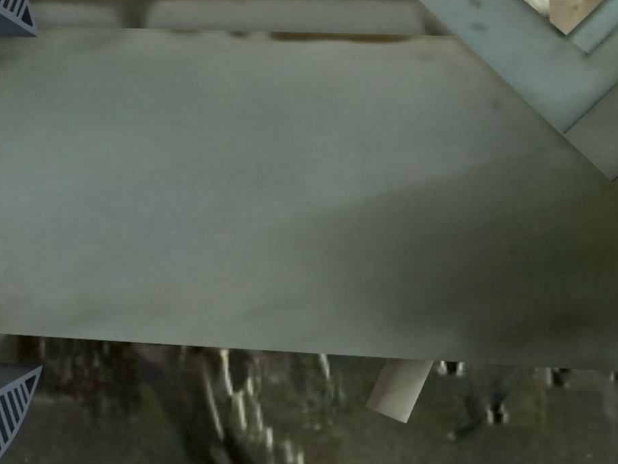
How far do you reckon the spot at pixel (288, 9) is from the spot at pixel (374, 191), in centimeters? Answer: 5.4 centimetres.
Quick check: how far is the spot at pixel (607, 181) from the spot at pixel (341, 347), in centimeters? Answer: 7.4 centimetres.
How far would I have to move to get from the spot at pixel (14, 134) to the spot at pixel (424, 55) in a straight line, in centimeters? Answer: 10.7 centimetres.
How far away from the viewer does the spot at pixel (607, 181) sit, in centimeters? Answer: 14.7 centimetres.
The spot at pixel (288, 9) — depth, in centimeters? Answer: 16.2 centimetres.
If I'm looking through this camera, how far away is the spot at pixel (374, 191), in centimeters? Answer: 14.9 centimetres.
